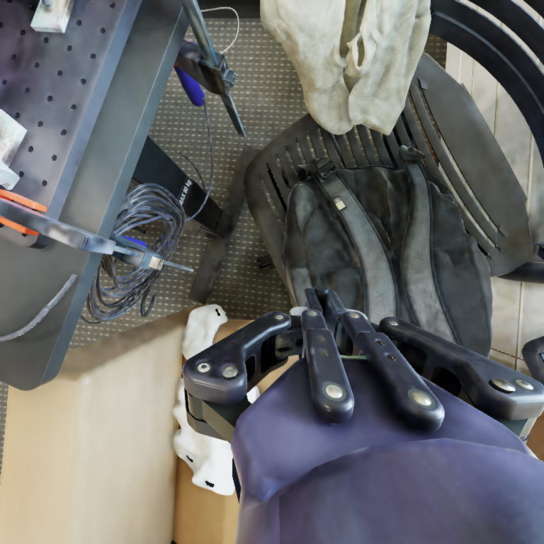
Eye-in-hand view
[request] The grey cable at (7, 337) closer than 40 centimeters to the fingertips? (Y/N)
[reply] Y
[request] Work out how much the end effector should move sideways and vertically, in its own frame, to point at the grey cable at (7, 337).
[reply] left: 27.0 centimeters, down: 4.5 centimeters
